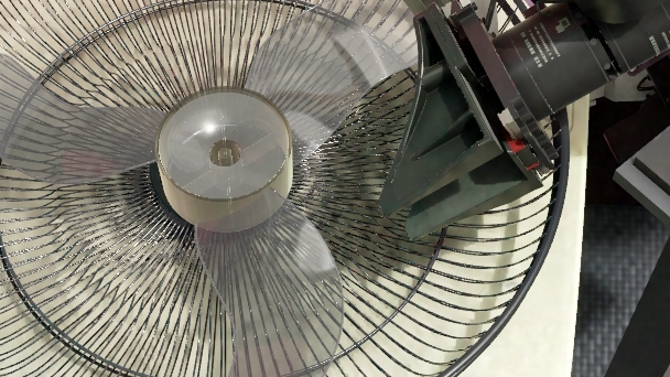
Could you check if the translucent fan blade at (267, 259) is closer to the camera than 10 inches? Reply YES or NO.
=> NO.
Is the spot at (580, 325) more than 40 inches from where the picture was taken? Reply YES or NO.
=> YES.
Which is closest to the camera between the spot at (488, 204) and the spot at (151, 79)?
=> The spot at (488, 204).
